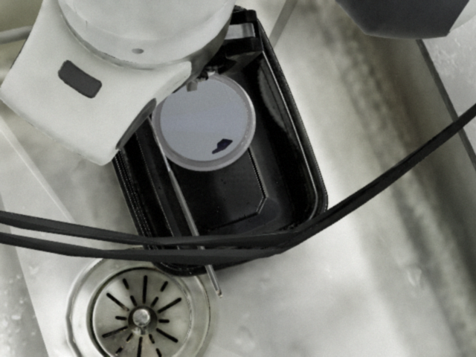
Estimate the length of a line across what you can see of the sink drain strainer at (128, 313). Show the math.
True size ≈ 8.3 cm
Endpoints: (92, 313), (191, 313)
Size in the image = 191 - 92 = 99 px
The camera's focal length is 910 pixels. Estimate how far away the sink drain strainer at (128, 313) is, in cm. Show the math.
Distance from the camera = focal length * true size / size in the image = 910 * 8.3 / 99 = 76.3 cm
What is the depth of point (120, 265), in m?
0.77
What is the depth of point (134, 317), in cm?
76.4
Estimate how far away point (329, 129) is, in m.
0.81
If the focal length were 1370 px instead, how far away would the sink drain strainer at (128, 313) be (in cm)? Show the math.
Distance from the camera = focal length * true size / size in the image = 1370 * 8.3 / 99 = 114.9 cm
